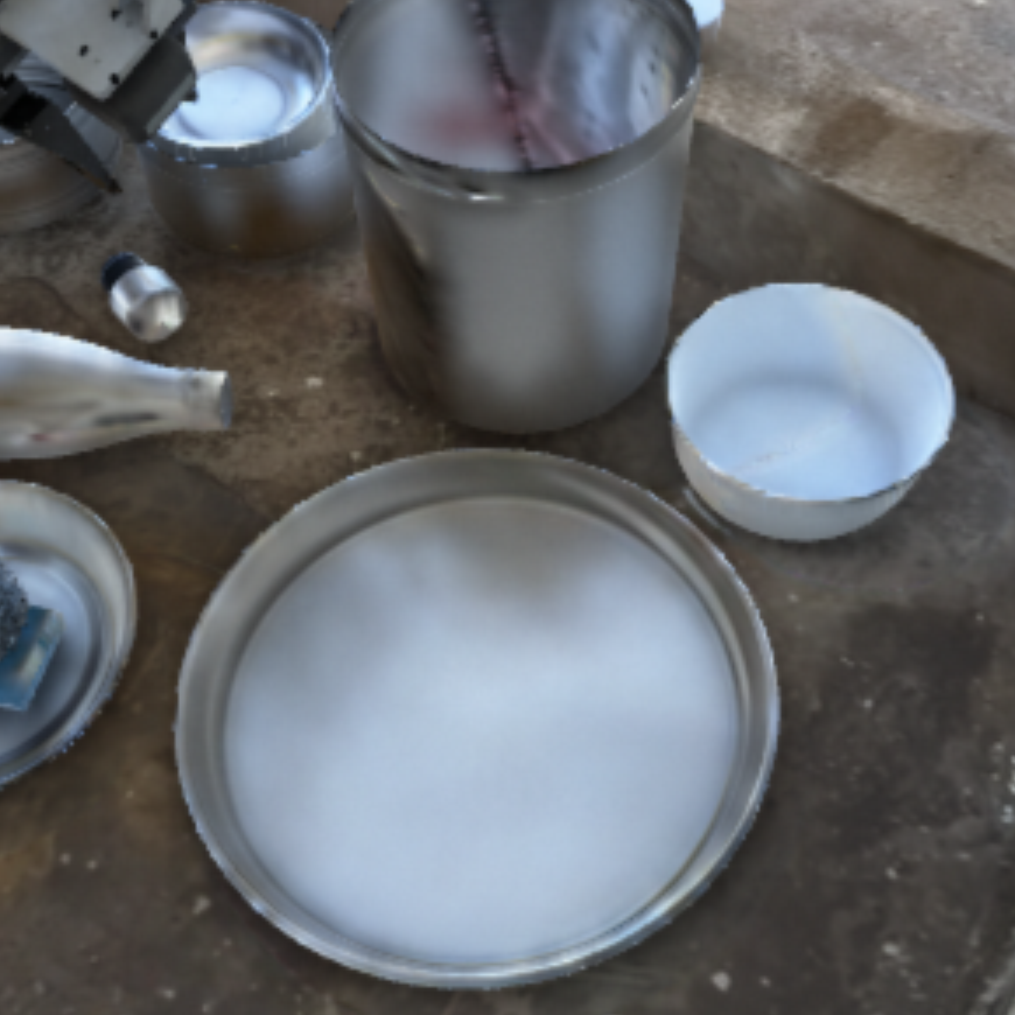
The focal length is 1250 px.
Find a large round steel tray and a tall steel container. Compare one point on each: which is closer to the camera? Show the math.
Large round steel tray: at (463, 656), depth ≈ 62.2 cm
Tall steel container: at (470, 138), depth ≈ 71.1 cm
Depths: 62.2 < 71.1
Closer: large round steel tray
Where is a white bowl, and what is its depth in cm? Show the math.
Position in the image: (764, 453)
Edge pixels: (668, 411), (954, 411)
Apparent size = 954 − 668 = 286 px
Actual size ≈ 14.4 cm
Depth = focal length × actual size ÷ apparent size = 1250 × 14.4 ÷ 286 = 62.9 cm
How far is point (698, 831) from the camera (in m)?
0.569
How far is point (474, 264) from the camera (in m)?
0.577
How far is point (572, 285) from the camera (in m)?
0.591
